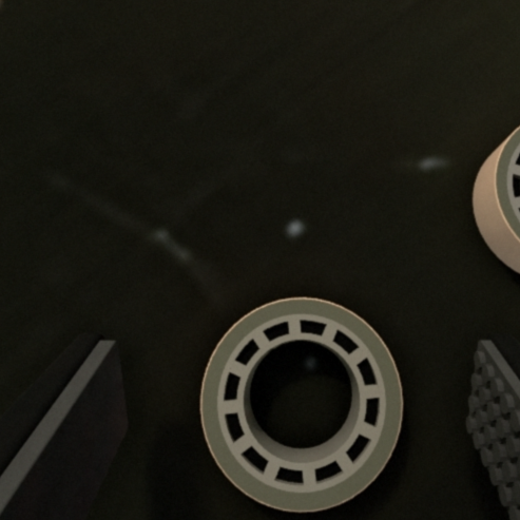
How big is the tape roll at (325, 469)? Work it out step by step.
Real size: about 4.4 cm
Edge pixels: (301, 297), (301, 511)
Size in the image = 511 - 297 = 214 px
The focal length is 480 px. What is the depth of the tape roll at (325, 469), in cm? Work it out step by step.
Depth = focal length * real size / size in the image = 480 * 4.4 / 214 = 9.9 cm
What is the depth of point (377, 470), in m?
0.102
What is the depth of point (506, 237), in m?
0.119
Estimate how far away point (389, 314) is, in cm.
12.5
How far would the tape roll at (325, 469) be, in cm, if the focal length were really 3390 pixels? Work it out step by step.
Depth = focal length * real size / size in the image = 3390 * 4.4 / 214 = 69.7 cm
